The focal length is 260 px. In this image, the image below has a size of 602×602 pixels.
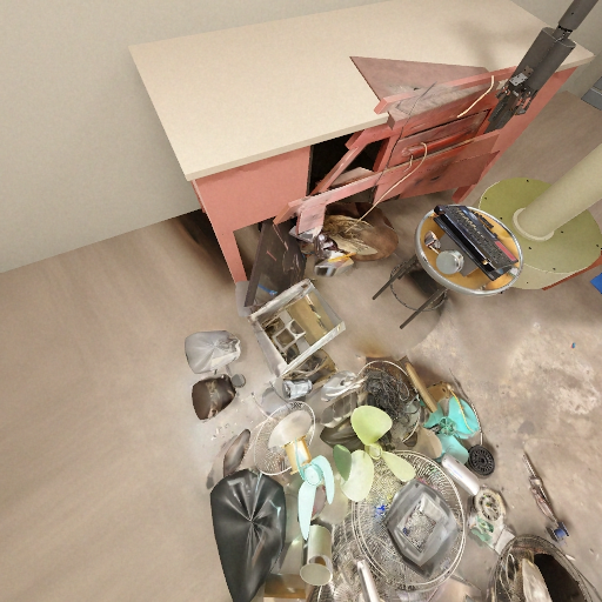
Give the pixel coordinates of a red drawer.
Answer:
(442, 132)

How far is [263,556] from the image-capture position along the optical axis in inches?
36.04

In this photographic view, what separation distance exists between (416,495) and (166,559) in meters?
0.977

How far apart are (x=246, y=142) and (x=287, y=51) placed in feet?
1.630

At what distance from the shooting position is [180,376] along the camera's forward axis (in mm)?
1223

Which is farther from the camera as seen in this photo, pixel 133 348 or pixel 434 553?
pixel 133 348

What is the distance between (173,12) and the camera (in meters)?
0.874

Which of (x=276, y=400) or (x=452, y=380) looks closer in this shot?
(x=276, y=400)

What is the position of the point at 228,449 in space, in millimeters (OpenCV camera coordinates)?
(-298, 613, 1070)

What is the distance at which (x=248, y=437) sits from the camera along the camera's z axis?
1.089 metres

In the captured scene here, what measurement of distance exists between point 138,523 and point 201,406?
18.53 inches

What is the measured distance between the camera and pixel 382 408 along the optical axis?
121.5cm

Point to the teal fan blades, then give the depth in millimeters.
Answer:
(460,415), 1194 millimeters

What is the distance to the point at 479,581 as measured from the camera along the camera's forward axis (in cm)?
99.1

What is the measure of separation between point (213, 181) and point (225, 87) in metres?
0.342

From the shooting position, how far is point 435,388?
3.944ft

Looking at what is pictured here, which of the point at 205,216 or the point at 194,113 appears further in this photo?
the point at 205,216

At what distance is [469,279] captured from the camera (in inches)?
34.90

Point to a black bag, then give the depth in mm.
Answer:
[242, 497], 969 mm

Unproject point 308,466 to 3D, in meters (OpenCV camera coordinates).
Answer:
(0.028, 0.599, 0.942)
